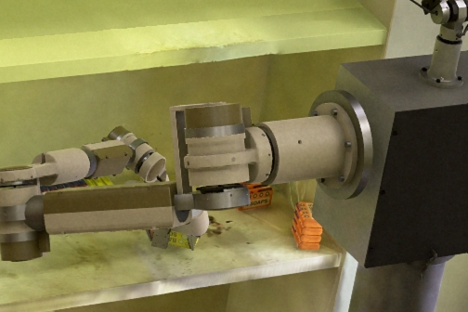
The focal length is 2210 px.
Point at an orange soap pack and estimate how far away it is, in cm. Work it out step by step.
Position in the image: (303, 227)
Endpoints: (306, 202), (306, 249)
Apparent span = 249 - 202 = 47 px
Physical span ≈ 9.0 cm
Depth = focal length · physical span / apparent span = 2210 · 9.0 / 47 = 423.2 cm
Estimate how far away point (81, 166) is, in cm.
351.9
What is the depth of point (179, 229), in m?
3.87
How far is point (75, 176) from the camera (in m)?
3.52
